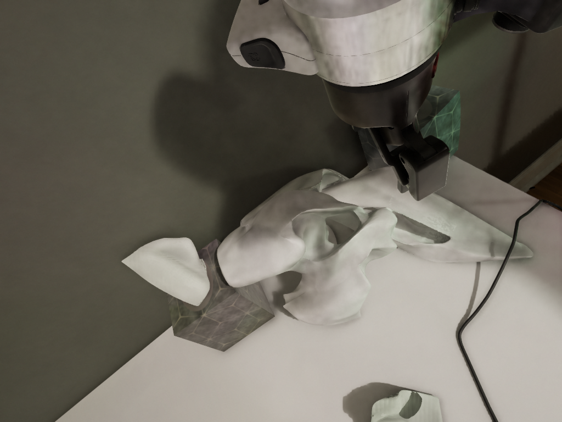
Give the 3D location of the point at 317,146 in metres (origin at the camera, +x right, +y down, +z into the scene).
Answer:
(0.063, -0.112, 0.517)

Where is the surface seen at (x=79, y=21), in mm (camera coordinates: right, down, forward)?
(-188, -177, 278)

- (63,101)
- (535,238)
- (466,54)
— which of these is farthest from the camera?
(466,54)

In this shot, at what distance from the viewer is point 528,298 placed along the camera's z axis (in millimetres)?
379

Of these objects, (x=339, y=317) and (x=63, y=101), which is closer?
(x=63, y=101)

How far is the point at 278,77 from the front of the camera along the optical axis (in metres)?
0.41

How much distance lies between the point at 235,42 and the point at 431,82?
131 mm

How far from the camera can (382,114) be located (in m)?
0.20

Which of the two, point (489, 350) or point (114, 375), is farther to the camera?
point (114, 375)

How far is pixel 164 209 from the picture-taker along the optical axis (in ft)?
1.44

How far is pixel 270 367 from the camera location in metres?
0.47

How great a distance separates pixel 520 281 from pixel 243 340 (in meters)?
0.42

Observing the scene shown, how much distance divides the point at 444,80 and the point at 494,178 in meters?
0.23

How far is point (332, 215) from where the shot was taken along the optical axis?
0.42 m

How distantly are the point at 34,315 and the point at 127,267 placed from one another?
0.14 meters

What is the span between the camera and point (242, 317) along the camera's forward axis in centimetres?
46.9

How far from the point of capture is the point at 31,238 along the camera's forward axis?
370mm
